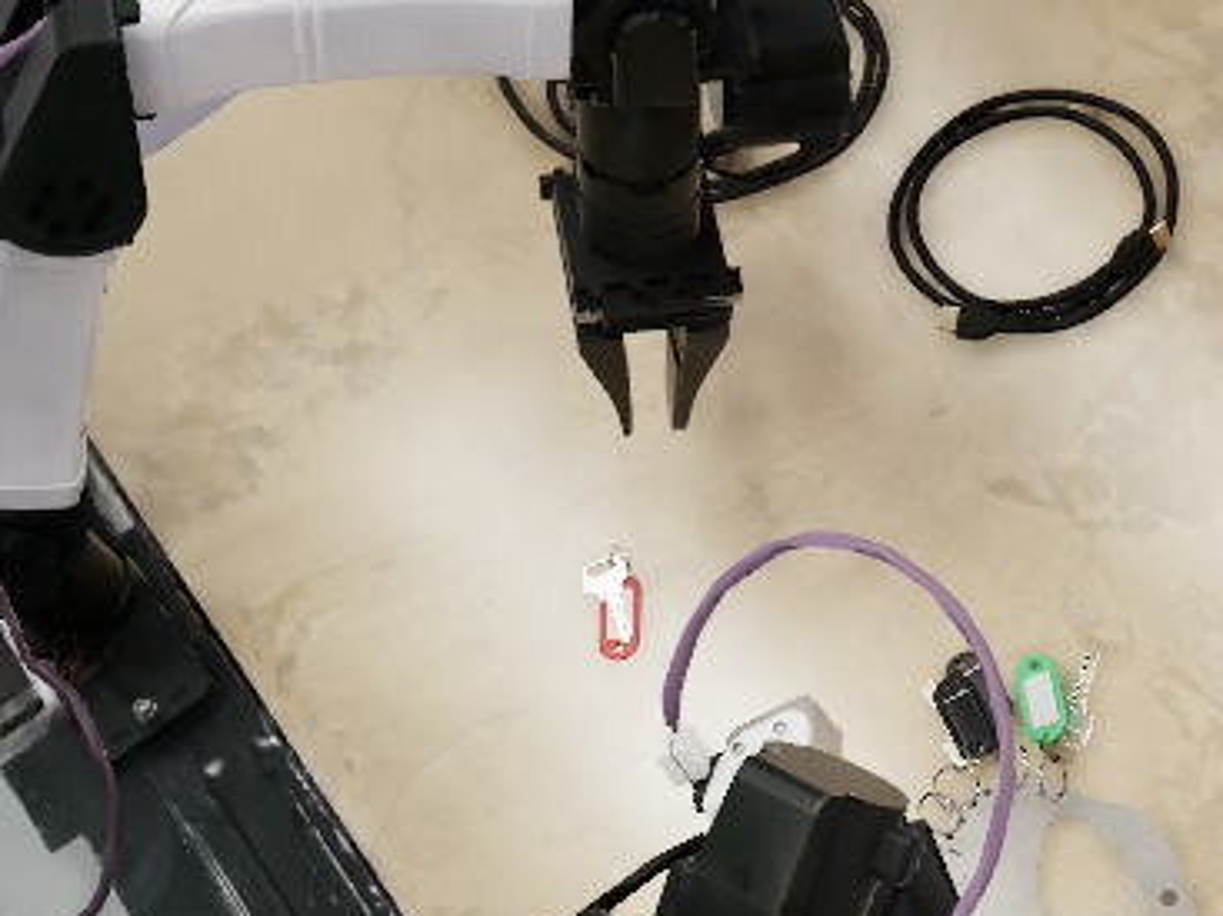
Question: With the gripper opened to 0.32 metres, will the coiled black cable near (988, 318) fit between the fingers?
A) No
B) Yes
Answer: B

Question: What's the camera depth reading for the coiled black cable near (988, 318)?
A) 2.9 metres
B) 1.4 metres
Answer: B

